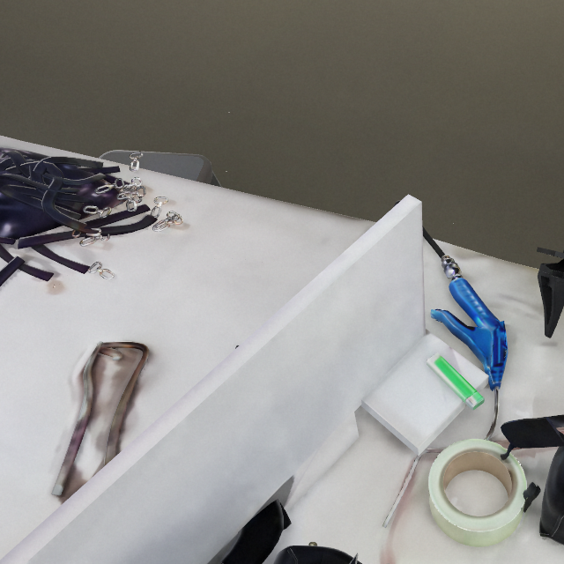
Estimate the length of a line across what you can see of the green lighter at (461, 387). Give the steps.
Actual size ≈ 8.7 cm
Edges: (430, 356), (479, 405)
Size in the image = √((479 − 430)² + (405 − 356)²) = 69 px
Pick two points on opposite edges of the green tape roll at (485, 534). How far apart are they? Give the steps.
Actual size ≈ 12.3 cm
Edges: (477, 438), (477, 547)
Size in the image = 547 − 438 = 109 px
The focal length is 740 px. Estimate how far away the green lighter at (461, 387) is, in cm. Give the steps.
Depth = focal length × actual size / size in the image = 740 × 8.7 / 69 = 93.3 cm
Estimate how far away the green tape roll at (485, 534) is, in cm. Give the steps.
Depth = focal length × actual size / size in the image = 740 × 12.3 / 109 = 83.5 cm
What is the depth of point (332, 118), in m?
2.527
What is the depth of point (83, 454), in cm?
98.0
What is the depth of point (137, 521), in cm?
66.2
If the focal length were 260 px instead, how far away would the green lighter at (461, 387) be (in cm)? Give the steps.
Depth = focal length × actual size / size in the image = 260 × 8.7 / 69 = 32.8 cm
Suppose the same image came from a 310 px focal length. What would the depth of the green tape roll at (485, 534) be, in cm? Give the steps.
Depth = focal length × actual size / size in the image = 310 × 12.3 / 109 = 35.0 cm
